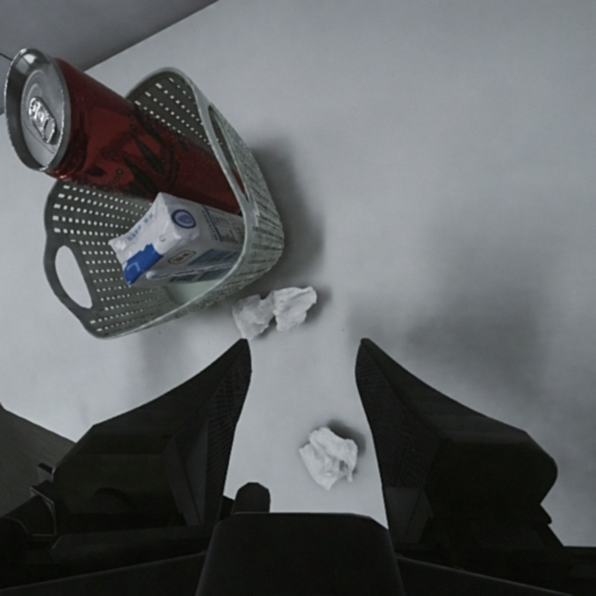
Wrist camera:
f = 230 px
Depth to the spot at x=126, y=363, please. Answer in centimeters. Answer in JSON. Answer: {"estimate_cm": 35.7}
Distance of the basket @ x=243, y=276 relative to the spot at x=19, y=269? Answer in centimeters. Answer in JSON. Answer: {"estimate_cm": 55.9}
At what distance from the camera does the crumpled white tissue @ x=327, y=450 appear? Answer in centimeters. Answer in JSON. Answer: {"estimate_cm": 23.4}
